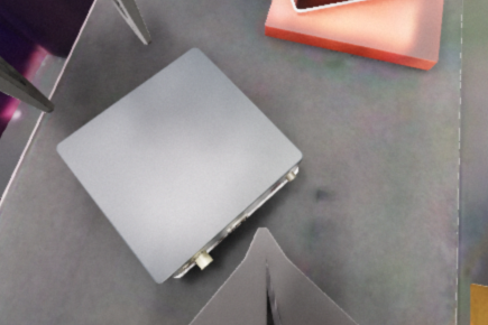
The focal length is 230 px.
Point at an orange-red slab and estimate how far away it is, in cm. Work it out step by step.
Pixel: (402, 37)
Edges: (269, 12), (440, 27)
Span in pixels = √((440 - 269)² + (27 - 12)²) = 172 px
Real span ≈ 13.3 cm
Depth = focal length × real span / span in pixels = 230 × 13.3 / 172 = 17.8 cm
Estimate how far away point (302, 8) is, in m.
0.173
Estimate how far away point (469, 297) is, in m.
0.143
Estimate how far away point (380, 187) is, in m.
0.158
